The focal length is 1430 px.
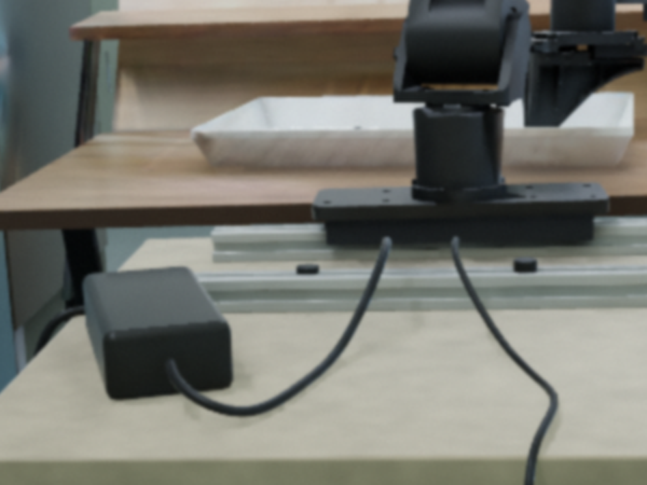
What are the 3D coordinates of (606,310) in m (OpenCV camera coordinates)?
(0.166, 0.040, 0.837)

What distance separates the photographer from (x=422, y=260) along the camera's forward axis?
0.985 metres

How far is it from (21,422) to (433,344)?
232 mm

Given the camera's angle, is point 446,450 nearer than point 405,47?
Yes

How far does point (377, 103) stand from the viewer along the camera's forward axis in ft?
4.837

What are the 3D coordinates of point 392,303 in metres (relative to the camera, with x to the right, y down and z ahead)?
(0.041, 0.036, 0.849)

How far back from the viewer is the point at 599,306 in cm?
84.0

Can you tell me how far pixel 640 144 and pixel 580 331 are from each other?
1.849 ft

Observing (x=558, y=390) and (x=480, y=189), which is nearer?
(x=558, y=390)

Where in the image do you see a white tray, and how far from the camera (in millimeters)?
[314,131], 1237 millimeters

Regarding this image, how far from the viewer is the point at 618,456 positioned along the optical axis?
60.4cm

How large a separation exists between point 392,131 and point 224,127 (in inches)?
7.90

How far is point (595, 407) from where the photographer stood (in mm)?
667

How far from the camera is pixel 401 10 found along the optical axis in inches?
60.88

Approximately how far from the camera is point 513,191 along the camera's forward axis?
997mm

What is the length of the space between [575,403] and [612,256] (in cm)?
31.9

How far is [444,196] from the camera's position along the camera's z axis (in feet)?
3.157

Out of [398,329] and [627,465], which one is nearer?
[627,465]
